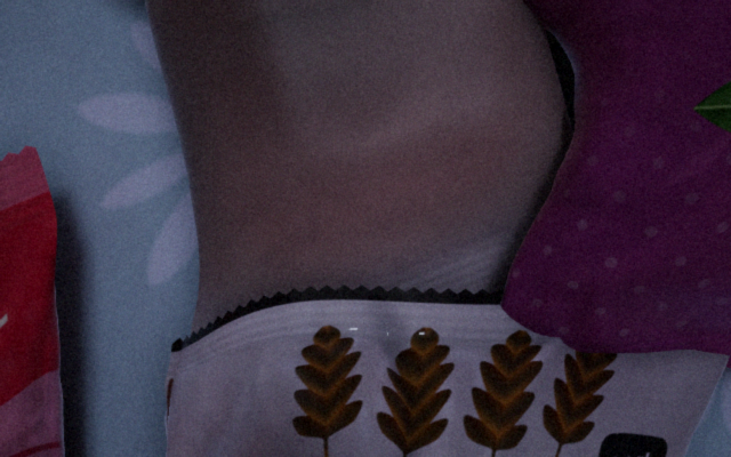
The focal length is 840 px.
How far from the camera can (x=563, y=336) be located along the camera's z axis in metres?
0.135

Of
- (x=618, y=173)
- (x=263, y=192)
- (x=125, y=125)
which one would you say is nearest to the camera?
(x=618, y=173)

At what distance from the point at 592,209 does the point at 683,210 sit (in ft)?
0.041

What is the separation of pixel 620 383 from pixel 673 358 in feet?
0.040

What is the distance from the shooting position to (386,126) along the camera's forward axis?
0.138m

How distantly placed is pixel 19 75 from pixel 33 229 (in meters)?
0.043

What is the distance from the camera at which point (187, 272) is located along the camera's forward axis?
0.546 ft

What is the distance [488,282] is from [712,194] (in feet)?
0.152

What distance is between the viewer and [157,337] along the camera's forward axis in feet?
0.546

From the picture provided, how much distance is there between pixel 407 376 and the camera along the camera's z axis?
4.98 inches

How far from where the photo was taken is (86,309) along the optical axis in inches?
6.54

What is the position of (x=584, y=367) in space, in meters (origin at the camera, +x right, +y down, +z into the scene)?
(0.035, 0.022, 0.134)

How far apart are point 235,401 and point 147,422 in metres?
0.044

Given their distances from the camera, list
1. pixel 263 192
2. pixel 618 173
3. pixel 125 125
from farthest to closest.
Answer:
pixel 125 125
pixel 263 192
pixel 618 173

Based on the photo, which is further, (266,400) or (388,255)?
(388,255)

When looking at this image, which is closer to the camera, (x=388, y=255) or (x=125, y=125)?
(x=388, y=255)

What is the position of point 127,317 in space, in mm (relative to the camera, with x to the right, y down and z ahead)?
(-47, 17, 166)

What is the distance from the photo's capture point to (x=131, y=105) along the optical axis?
167 mm

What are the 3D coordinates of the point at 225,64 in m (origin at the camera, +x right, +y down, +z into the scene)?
(-0.023, -0.027, 0.139)

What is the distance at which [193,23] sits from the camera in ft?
0.455

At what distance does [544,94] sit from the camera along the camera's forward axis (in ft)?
0.461

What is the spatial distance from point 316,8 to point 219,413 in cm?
6.7
